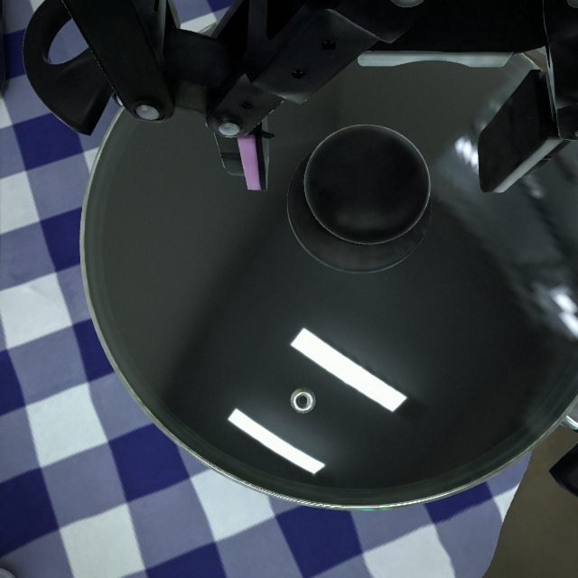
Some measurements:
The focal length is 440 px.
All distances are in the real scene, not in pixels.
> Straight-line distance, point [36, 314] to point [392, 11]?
About 30.9 centimeters.
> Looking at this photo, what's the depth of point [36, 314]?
About 30.4 centimeters.
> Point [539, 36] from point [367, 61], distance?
About 3.2 centimeters.
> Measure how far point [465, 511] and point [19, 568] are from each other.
About 28.0 centimeters.
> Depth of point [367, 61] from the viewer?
About 9.0 centimeters.
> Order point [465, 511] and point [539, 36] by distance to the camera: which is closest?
Point [539, 36].
